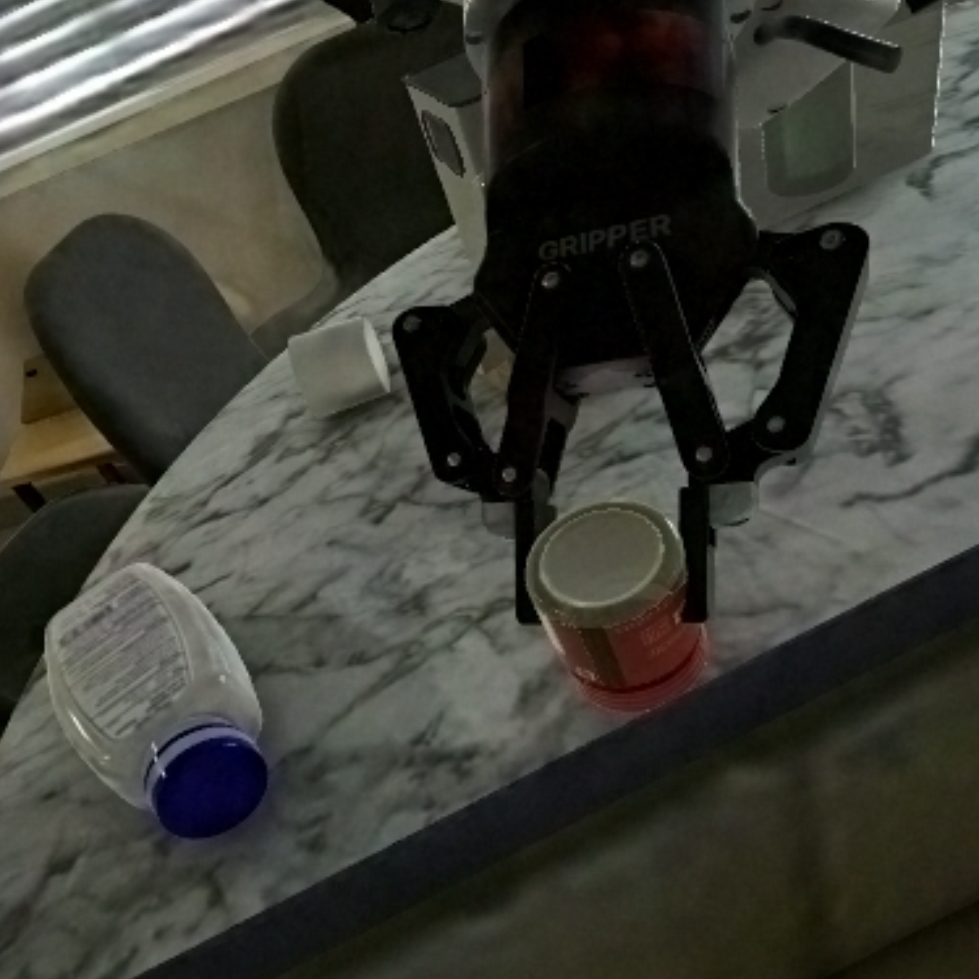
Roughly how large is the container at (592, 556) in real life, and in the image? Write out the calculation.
Actual size: about 5.4 cm
Opposite edges: (591, 502), (630, 685)
Size in the image = sqrt((630 - 591)^2 + (685 - 502)^2) = 187 px
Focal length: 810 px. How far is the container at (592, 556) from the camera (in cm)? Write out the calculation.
Depth = focal length * actual size / size in the image = 810 * 5.4 / 187 = 23.4 cm
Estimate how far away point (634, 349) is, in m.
0.23
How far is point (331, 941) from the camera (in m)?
0.12
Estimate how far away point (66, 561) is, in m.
1.12
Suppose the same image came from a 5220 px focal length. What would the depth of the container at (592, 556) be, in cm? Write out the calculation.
Depth = focal length * actual size / size in the image = 5220 * 5.4 / 187 = 150.7 cm
